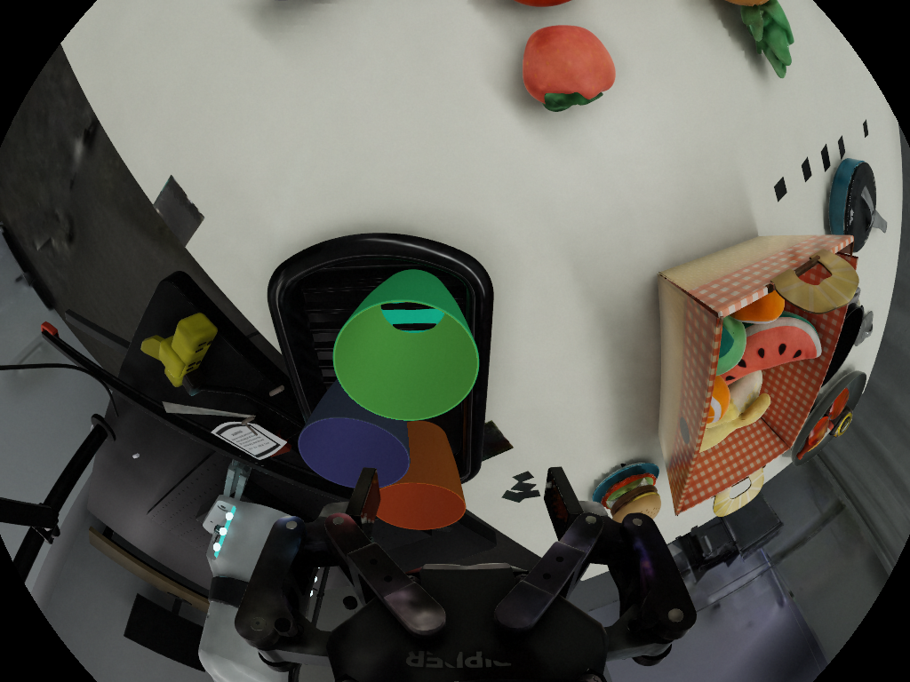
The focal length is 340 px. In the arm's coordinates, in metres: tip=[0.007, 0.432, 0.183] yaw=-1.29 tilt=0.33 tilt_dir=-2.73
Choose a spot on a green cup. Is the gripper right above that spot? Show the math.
Green cup: at (430, 368)
Going straight down, the gripper lands at: (453, 355)
Error right in the picture ≈ -0.017 m
Error up in the picture ≈ 0.017 m (measured parallel to the ground, though from here the point appears below the landing spot)
Picture right, in the arm's axes = (cos(yaw), sin(yaw)) = (cos(-1.29), sin(-1.29)) = (0.277, -0.961)
Picture up, in the arm's axes = (-sin(yaw), cos(yaw)) = (0.961, 0.277)
Move = error right × picture right + error up × picture up = -0.017 × (0.277, -0.961) + 0.017 × (0.961, 0.277) = (0.012, 0.021) m
New position = tip + move = (0.007, 0.432) + (0.012, 0.021) = (0.019, 0.453) m
Length of the move = √(0.012² + 0.021²) = 0.024 m
Lined up (within 0.02 m)? 0.024 ≥ 0.02, so no
